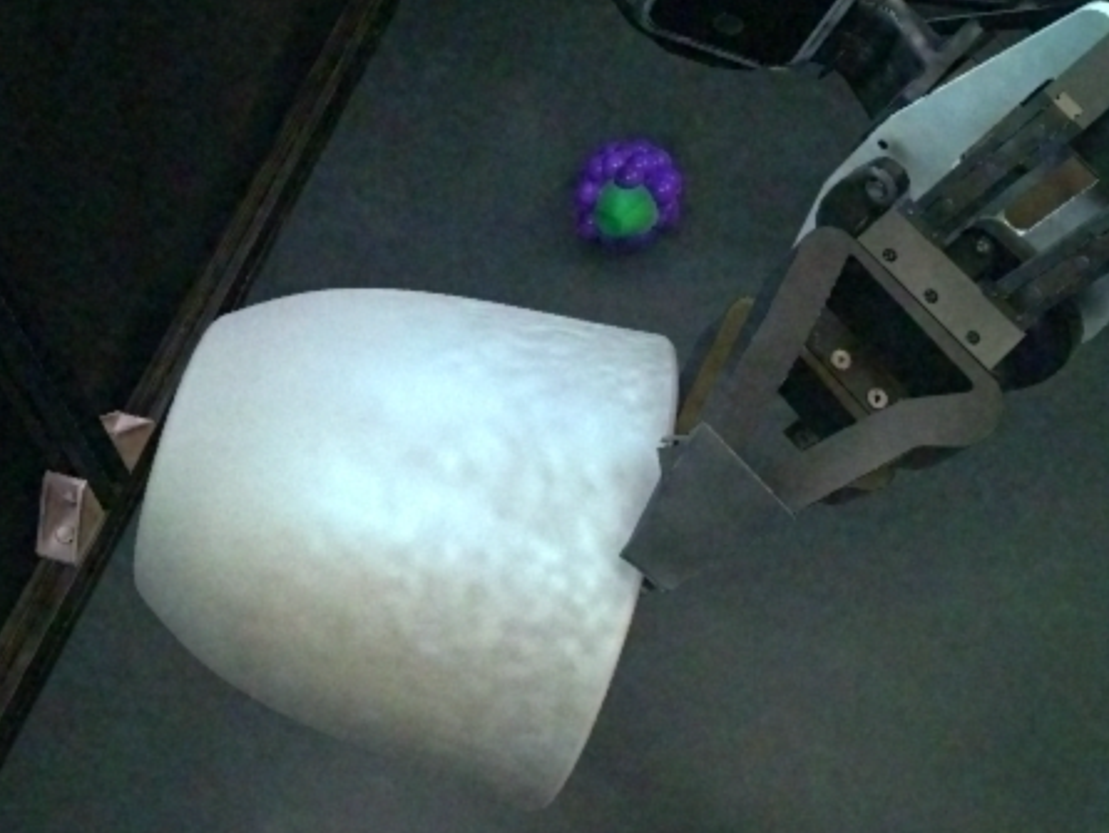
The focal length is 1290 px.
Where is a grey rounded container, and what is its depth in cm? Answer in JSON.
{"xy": [481, 593], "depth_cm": 27.3}
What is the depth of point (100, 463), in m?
0.559
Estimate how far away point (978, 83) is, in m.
0.265
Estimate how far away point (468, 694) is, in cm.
28.0
